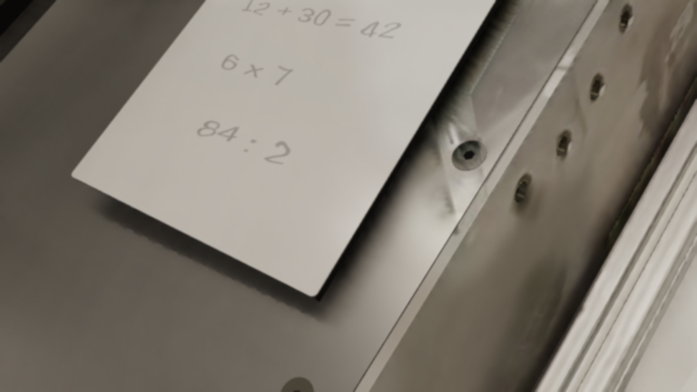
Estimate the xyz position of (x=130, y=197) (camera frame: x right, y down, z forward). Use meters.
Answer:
(-0.124, 0.001, 0.373)

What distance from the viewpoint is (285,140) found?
1.148 ft

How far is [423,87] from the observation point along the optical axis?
33.2cm

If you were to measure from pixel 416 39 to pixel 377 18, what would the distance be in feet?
0.106

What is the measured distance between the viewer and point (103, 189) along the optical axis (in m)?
0.386

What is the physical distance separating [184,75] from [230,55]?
3.2cm

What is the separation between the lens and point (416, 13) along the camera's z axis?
0.362m

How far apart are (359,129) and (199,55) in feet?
0.465

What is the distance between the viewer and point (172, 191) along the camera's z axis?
36.2cm

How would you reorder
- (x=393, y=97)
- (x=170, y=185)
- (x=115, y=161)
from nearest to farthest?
1. (x=393, y=97)
2. (x=170, y=185)
3. (x=115, y=161)

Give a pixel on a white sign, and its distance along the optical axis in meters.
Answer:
(252, 122), 0.366 meters

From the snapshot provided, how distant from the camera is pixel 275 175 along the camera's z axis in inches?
13.37

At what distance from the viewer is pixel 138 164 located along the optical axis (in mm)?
385

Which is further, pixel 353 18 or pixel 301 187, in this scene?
pixel 353 18

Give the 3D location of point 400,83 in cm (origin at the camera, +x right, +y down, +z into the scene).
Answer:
(2.7, -5.8, 34.0)

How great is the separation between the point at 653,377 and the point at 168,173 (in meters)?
0.324

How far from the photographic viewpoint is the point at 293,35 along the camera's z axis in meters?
0.392

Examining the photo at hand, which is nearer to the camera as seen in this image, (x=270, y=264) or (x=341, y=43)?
(x=270, y=264)
